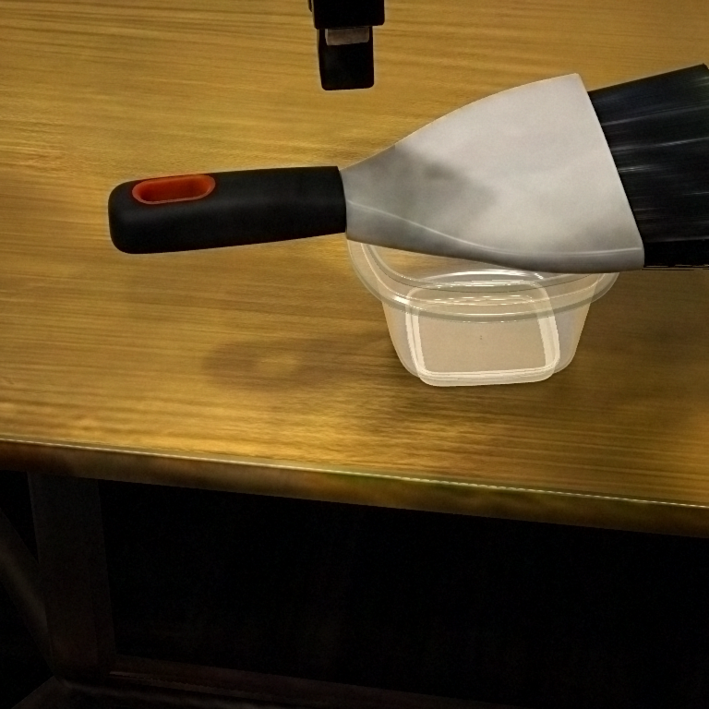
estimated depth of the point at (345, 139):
117 centimeters
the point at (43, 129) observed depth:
118 centimeters
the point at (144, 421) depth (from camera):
100 centimeters
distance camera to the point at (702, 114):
101 centimeters
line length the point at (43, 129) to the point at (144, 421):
25 centimeters
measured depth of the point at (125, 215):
95 centimeters
